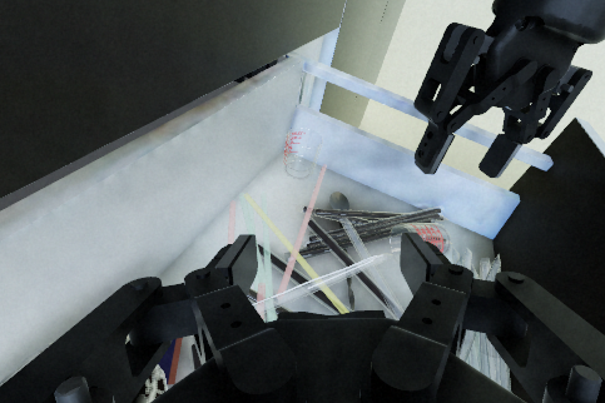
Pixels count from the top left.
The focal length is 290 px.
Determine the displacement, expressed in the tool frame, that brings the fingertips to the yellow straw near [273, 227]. left: 2.1 inches, then down: 1.4 inches, then forward: 5.2 inches
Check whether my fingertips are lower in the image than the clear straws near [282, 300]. no
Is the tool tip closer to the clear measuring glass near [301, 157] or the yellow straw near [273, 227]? yellow straw
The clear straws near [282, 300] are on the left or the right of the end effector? left
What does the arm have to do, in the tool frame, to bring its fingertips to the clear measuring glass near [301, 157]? left: 1.2 inches, then up: 0.9 inches, then forward: 8.1 inches
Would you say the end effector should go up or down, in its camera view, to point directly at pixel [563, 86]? up
